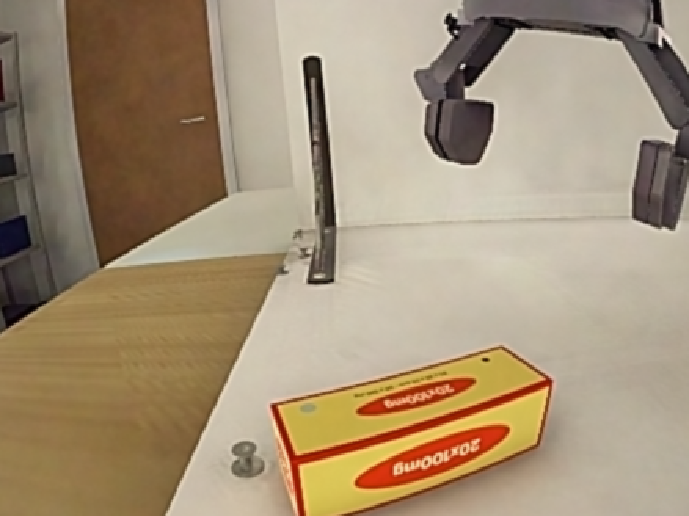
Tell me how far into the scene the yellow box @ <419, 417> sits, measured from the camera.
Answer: 0.108 m
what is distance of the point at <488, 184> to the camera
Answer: 0.467 m
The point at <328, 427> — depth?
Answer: 0.107 m
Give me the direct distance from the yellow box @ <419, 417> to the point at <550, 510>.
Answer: 0.048 m
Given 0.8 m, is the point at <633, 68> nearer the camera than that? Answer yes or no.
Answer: Yes
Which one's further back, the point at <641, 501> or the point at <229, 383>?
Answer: The point at <229, 383>
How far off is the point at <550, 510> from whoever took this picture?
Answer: 0.099 m
